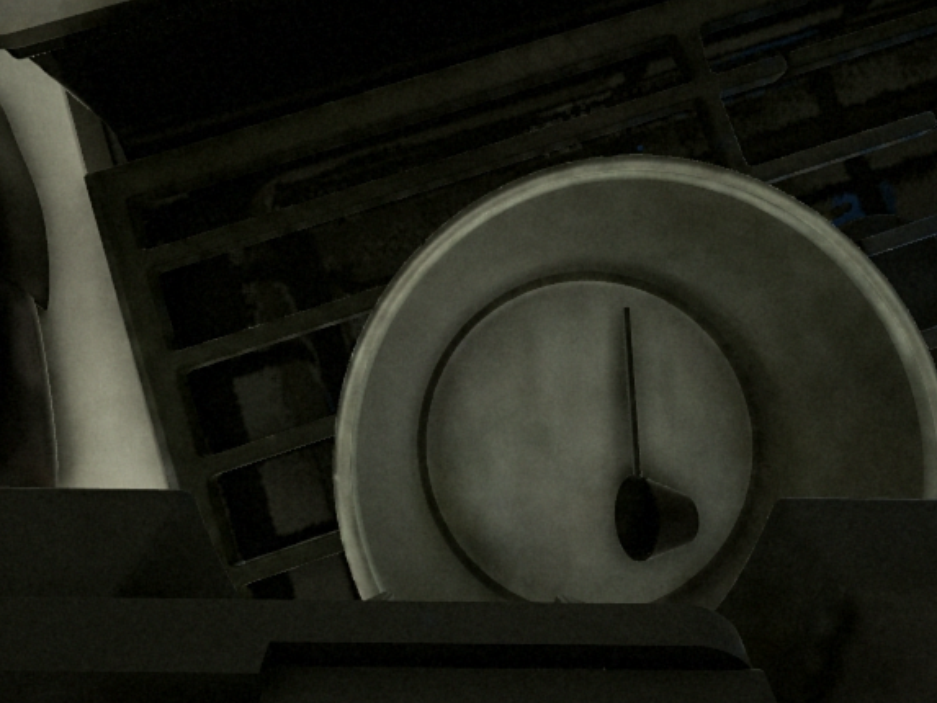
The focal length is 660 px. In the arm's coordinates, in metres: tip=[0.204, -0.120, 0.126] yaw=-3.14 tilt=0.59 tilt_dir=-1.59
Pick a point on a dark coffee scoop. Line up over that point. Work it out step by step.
Dark coffee scoop: at (653, 515)
Going straight down, the gripper lands at: (469, 517)
Error right in the image ≈ 0.082 m
Error up in the image ≈ 0.002 m
Image right, in the arm's axes = (cos(yaw), sin(yaw)) = (cos(-3.14), sin(-3.14)) = (-1.000, -0.002)
Image up, in the arm's axes = (-sin(yaw), cos(yaw)) = (0.002, -1.000)
Move = error right · image right + error up · image up = 0.082 · (-1.000, -0.002) + 0.002 · (0.002, -1.000) = (-0.082, -0.002) m
New position = tip + move = (0.204, -0.120) + (-0.082, -0.002) = (0.122, -0.122) m
Length of the move = √((-0.082)² + (-0.002)²) = 0.082 m
Already lined up (within 0.02 m)? 0.082 ≥ 0.02, so no
